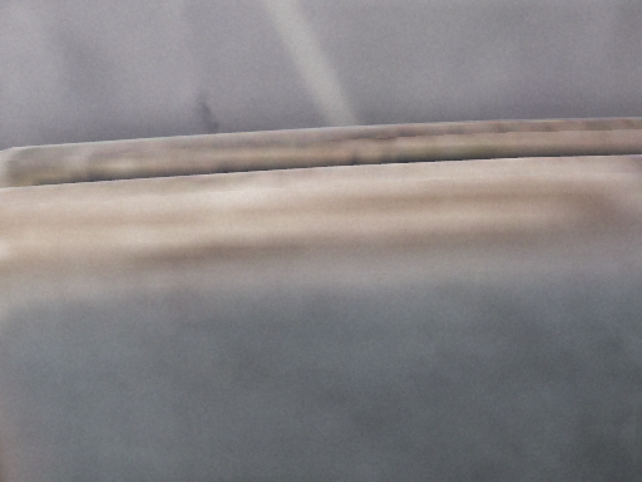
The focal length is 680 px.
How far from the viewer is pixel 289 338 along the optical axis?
6.5 cm

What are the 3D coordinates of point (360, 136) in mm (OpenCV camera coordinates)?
(4, -11, 74)

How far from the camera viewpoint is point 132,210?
5.9 cm

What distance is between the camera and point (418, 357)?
2.59 inches

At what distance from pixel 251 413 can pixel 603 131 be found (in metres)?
0.048

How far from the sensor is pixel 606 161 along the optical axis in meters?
0.060

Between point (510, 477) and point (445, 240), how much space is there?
2.9cm

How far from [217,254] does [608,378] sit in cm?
4.0

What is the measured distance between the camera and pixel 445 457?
0.233 feet

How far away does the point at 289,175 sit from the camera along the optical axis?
0.060 m

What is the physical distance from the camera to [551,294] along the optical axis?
6.3 centimetres

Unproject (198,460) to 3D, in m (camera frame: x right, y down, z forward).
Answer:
(-0.013, 0.023, 0.071)

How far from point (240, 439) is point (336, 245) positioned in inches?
0.94

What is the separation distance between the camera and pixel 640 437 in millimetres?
70

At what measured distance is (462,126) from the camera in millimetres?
74

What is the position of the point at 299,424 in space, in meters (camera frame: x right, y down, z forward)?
(-0.002, 0.019, 0.069)
